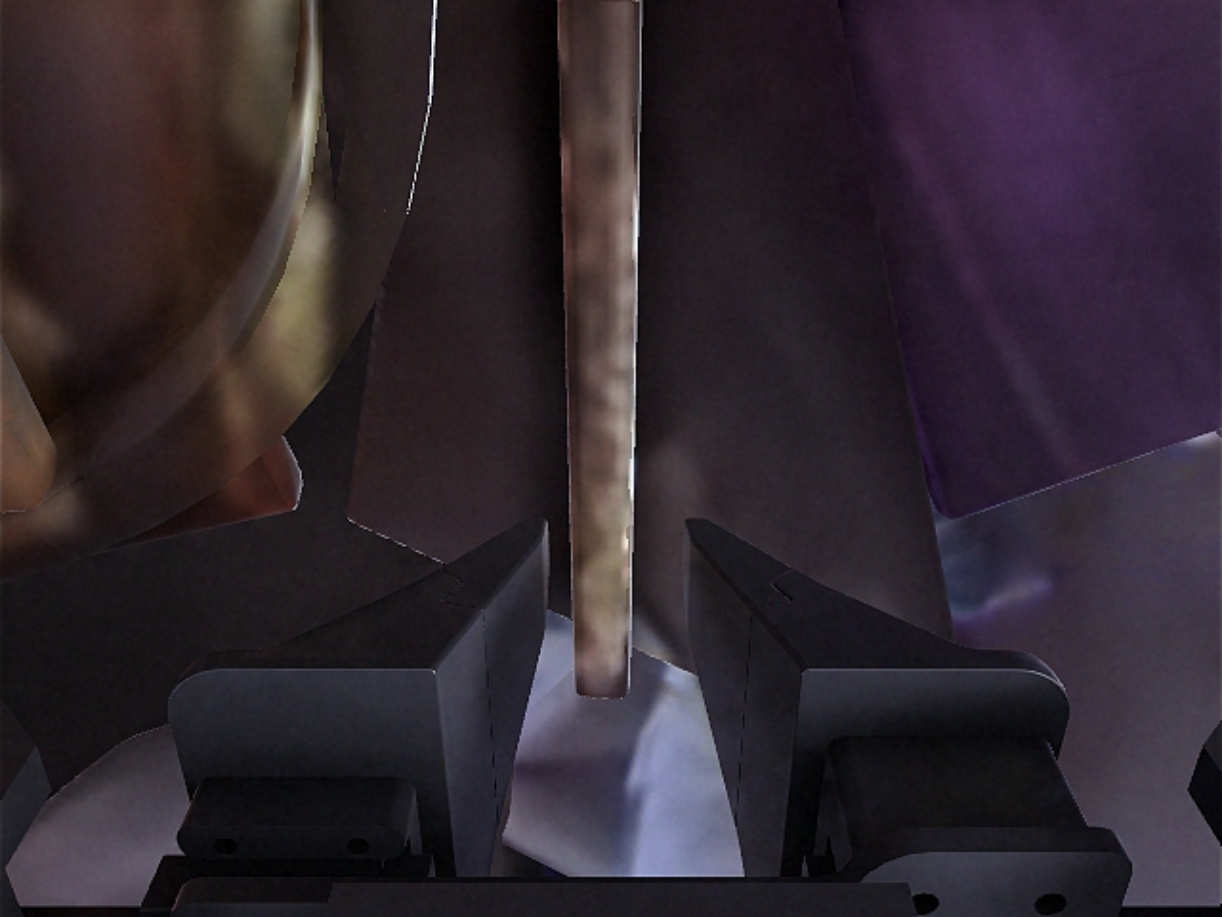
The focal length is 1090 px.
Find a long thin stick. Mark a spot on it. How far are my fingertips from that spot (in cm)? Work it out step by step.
Where the fingertips would meet: at (615, 536), depth ≈ 18.8 cm
Long thin stick: at (602, 503), depth ≈ 24.1 cm
Forward = object depth − fingertip depth = 24.1 − 18.8 = 5.3 cm
Right of the fingertips ≈ -0.3 cm
Down from the fingertips ≈ -0.4 cm
Distance = √(forward² + right² + down²) = √(5.3² + (-0.3)² + (-0.4)²) = 5.3 cm
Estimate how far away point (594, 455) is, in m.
0.234
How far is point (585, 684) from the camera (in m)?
0.275
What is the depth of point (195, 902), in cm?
10.3
